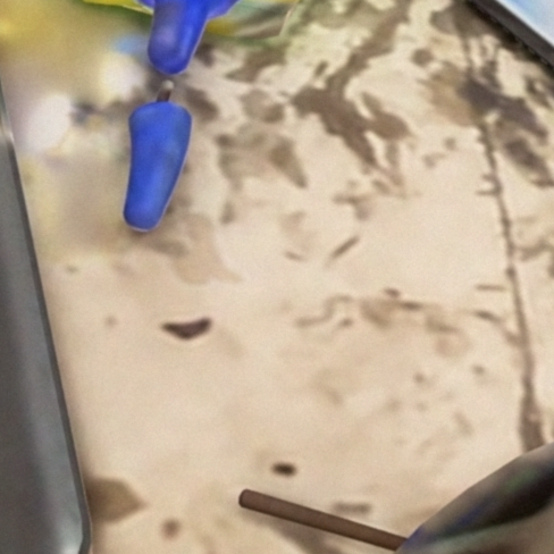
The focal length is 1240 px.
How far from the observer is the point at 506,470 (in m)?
0.097

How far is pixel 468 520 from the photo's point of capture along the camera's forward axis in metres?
0.092

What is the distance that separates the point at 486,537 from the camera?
8.9cm

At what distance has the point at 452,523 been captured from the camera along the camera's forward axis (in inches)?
3.65

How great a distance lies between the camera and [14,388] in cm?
17.4
